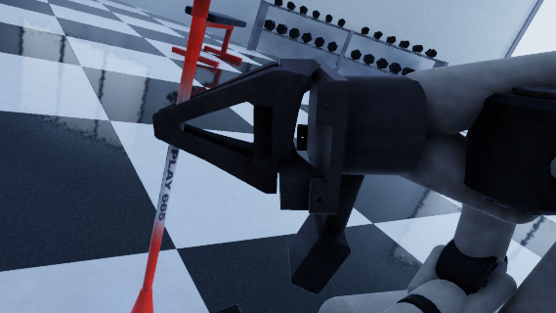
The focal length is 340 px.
**Question:** Which of these two is further from the camera: point (x=302, y=242), point (x=91, y=291)?
**Answer:** Probably point (x=91, y=291).

**Question:** Is point (x=424, y=241) less than 100 inches away from where the picture was taken? (Y/N)
**Answer:** Y.

**Question:** Please report how much more distance separates the camera from point (x=194, y=179) than from point (x=50, y=199).
**Answer:** by 13.7 inches

**Question:** Can you tell if point (x=474, y=102) is more than 3 inches away from the camera? (Y/N)
**Answer:** Y.

